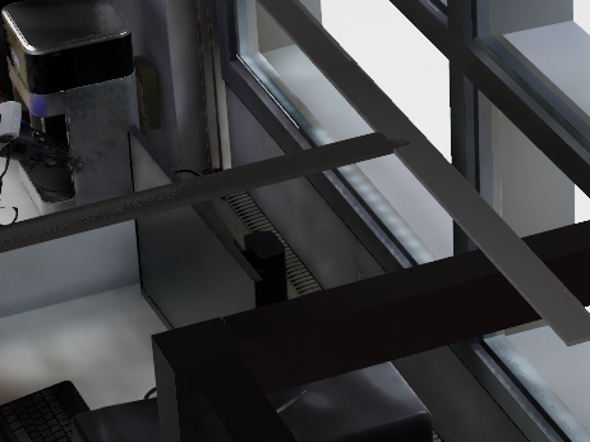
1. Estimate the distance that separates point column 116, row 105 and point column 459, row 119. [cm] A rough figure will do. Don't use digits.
One hundred fourteen centimetres.
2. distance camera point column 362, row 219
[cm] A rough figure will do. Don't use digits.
Four hundred fifty-two centimetres.
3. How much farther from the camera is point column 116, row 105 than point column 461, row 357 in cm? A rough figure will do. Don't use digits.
Seventy-five centimetres.
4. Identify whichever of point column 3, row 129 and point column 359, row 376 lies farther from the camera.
Point column 3, row 129.
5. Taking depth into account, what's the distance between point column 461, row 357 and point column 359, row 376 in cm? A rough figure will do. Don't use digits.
Twenty-nine centimetres.
